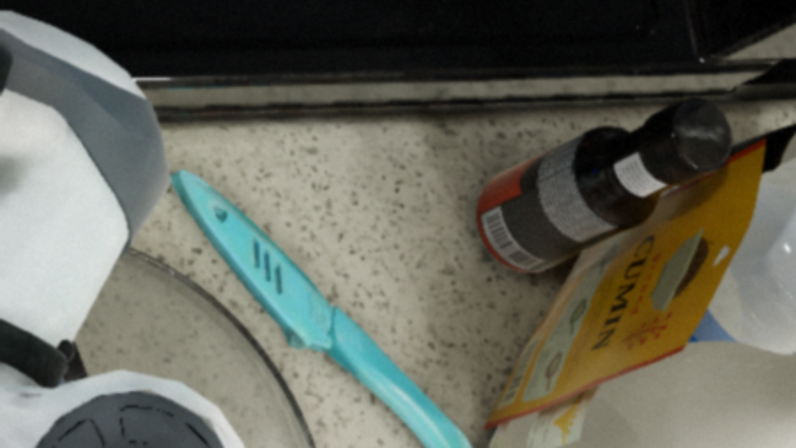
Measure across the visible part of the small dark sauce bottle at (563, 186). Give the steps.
True size ≈ 5.0 cm
Endpoints: (546, 151), (592, 246)
Size in pixels = √((592 − 546)² + (246 − 151)²) = 106 px
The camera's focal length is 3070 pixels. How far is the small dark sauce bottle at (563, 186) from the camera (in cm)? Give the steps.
Depth = focal length × true size ÷ size in pixels = 3070 × 5.0 ÷ 106 = 144.8 cm
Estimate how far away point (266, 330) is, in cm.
141.5
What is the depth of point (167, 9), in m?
1.37
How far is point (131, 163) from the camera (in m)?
0.99
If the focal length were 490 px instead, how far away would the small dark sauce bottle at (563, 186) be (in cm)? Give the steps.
Depth = focal length × true size ÷ size in pixels = 490 × 5.0 ÷ 106 = 23.1 cm
